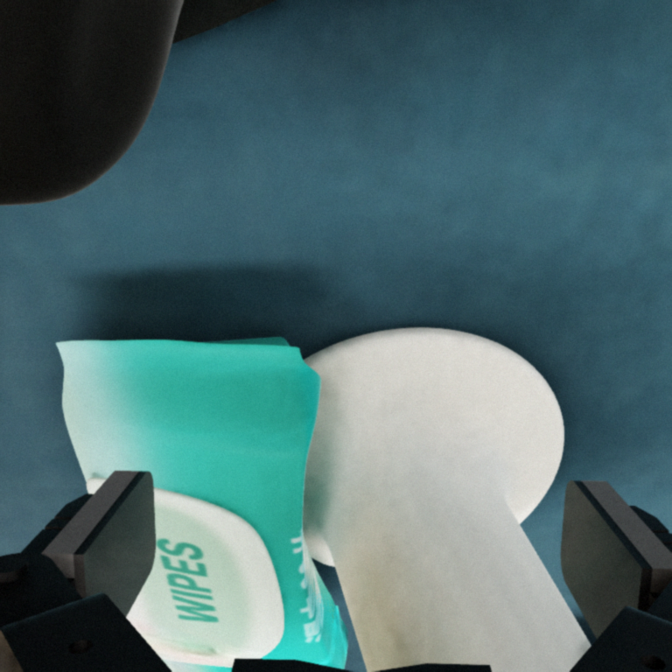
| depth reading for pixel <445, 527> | 233 mm |
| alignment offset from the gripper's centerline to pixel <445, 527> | 30 mm right, then 43 mm down |
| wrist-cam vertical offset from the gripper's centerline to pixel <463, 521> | 42 mm down |
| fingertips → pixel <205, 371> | 89 mm |
